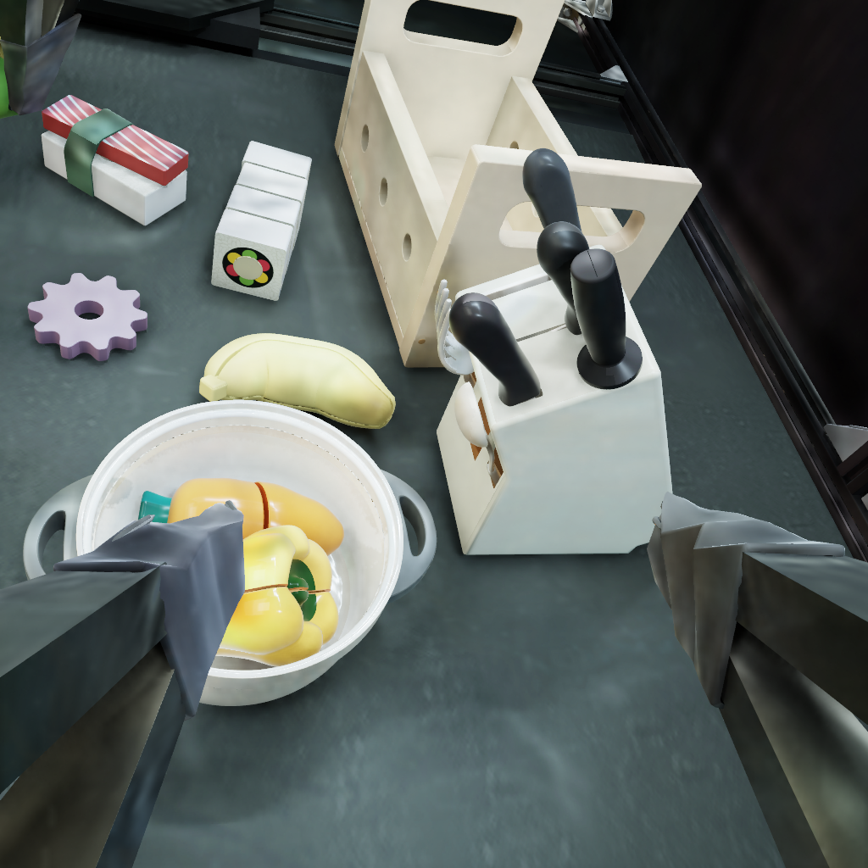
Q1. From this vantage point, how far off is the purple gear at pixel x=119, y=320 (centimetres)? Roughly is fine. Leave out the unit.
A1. 39

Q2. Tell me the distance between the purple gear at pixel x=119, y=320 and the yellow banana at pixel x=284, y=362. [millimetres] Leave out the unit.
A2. 90

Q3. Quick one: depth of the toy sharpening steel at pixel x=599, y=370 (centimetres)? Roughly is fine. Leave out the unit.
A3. 28

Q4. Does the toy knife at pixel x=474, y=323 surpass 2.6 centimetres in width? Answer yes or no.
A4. No

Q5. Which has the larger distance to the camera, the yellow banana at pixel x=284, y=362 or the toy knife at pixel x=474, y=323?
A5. yellow banana

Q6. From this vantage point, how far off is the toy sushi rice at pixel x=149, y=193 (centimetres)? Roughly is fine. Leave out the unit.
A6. 43

